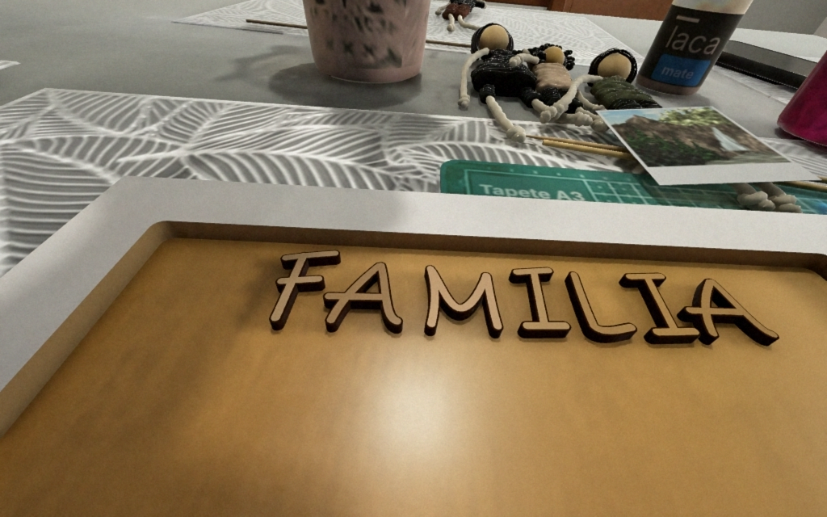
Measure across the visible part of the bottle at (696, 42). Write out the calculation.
Real span ≈ 4.5 cm
Opposite edges: (662, 22), (719, 56)
Span in pixels = √((719 − 662)² + (56 − 22)²) = 66 px
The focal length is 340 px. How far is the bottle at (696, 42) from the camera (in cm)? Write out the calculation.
Distance = focal length × real span / span in pixels = 340 × 4.5 / 66 = 23.2 cm
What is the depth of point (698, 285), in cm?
9.2
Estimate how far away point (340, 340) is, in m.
0.07
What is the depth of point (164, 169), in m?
0.13
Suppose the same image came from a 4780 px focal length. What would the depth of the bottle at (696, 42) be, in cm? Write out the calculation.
Distance = focal length × real span / span in pixels = 4780 × 4.5 / 66 = 325.9 cm
